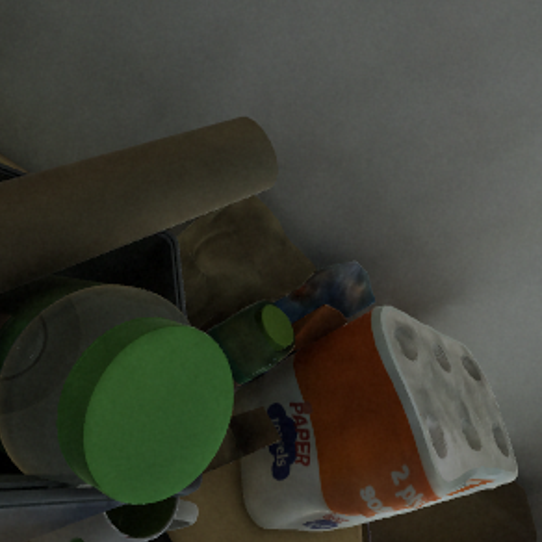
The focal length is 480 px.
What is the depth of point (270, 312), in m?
0.62
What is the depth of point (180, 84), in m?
0.59
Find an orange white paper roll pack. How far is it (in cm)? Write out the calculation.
Pixel: (368, 379)
Endpoints: (337, 328), (389, 515)
Span in pixels = sqrt((389 - 337)**2 + (515 - 328)**2) = 194 px
Physical span ~ 23.3 cm
Depth = focal length * physical span / span in pixels = 480 * 23.3 / 194 = 57.6 cm
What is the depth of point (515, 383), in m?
0.99
